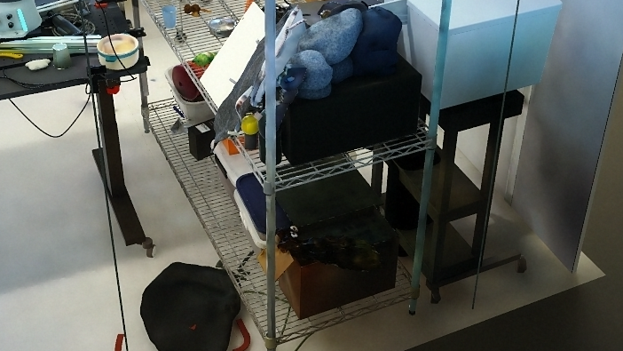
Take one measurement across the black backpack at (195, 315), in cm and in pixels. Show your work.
Real size ≈ 31.0 cm
Edge pixels: (142, 298), (231, 327)
Apparent size = sqrt((231 - 142)^2 + (327 - 298)^2) = 94 px
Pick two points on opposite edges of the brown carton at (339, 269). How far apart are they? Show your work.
Real size ≈ 27.1 cm
Edge pixels: (327, 218), (348, 303)
Apparent size = sqrt((348 - 327)^2 + (303 - 218)^2) = 88 px
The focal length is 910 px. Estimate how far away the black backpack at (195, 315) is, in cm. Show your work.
Depth = focal length * real size / apparent size = 910 * 31.0 / 94 = 300.1 cm
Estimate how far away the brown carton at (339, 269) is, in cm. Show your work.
Depth = focal length * real size / apparent size = 910 * 27.1 / 88 = 280.2 cm
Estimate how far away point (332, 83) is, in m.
2.436
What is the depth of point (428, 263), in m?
2.961
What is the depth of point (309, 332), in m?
2.766
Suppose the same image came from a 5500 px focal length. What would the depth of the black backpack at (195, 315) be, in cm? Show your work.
Depth = focal length * real size / apparent size = 5500 * 31.0 / 94 = 1813.8 cm
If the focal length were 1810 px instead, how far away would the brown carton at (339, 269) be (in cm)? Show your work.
Depth = focal length * real size / apparent size = 1810 * 27.1 / 88 = 557.4 cm
